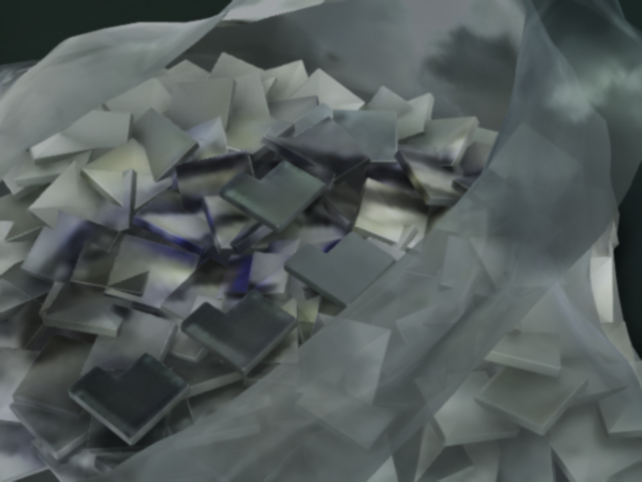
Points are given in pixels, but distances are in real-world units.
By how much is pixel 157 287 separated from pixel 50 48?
12.0 centimetres

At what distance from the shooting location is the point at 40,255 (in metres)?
0.298

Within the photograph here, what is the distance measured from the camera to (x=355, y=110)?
1.075 feet

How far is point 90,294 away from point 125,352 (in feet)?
0.065

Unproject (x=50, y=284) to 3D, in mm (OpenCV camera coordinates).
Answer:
(-67, 11, 295)

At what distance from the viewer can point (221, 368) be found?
10.69 inches

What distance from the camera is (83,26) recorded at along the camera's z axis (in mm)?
382

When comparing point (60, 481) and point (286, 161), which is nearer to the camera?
point (60, 481)

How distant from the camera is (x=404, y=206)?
0.999 ft

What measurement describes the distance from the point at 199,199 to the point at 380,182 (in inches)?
1.86

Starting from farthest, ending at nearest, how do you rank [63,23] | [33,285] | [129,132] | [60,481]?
[63,23] > [129,132] > [33,285] > [60,481]

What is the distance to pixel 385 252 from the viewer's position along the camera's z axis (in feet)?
0.935

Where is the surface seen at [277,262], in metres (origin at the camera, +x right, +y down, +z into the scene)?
(-0.011, 0.005, 0.291)

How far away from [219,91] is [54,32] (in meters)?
0.083

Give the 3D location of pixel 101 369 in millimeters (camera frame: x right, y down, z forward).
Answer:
(-49, 28, 266)

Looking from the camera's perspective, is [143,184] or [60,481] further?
[143,184]

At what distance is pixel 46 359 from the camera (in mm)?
281

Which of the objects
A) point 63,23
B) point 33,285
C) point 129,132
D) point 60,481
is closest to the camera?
point 60,481

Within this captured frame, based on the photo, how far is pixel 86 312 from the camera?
0.923 ft

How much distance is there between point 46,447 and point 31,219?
2.74 inches

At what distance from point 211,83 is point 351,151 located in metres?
0.045

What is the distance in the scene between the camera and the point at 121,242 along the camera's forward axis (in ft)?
0.969
